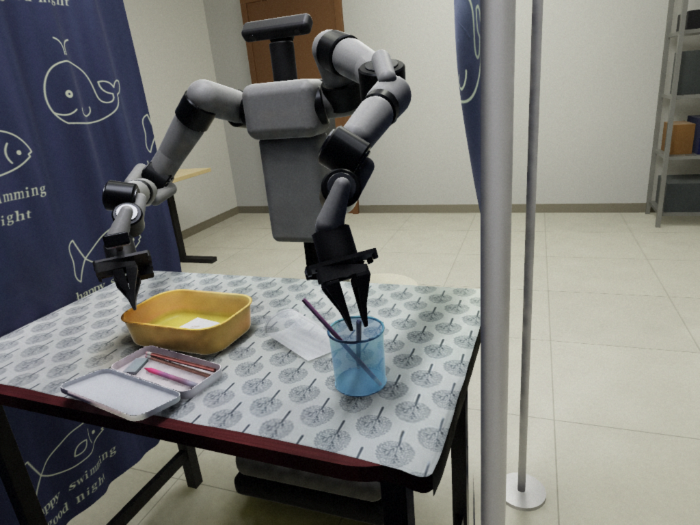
distant one of the white translucent bag at 281,330, the yellow container at 182,304: yellow container
depth at the point at 95,329 (inches): 43.0
the point at 305,85 z distance from camera (inches): 45.3
the yellow container at 182,304 → the point at 465,413 length (inches): 27.3
Euclidean distance the point at 494,422 to the white translucent bag at 281,330 (inches): 21.9
